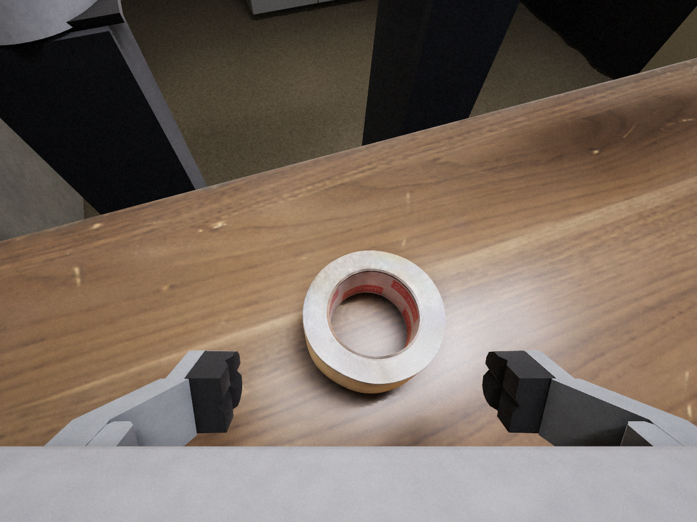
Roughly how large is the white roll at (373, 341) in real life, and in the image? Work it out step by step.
Real size ~ 6.9 cm
Opposite edges: (373, 250), (373, 393)
Size in the image = 393 - 250 = 143 px
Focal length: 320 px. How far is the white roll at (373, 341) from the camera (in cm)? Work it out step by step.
Depth = focal length * real size / size in the image = 320 * 6.9 / 143 = 15.4 cm
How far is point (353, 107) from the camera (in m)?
1.571
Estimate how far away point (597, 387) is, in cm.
7.9
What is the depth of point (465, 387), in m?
0.162
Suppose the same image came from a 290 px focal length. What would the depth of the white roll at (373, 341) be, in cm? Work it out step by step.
Depth = focal length * real size / size in the image = 290 * 6.9 / 143 = 14.0 cm
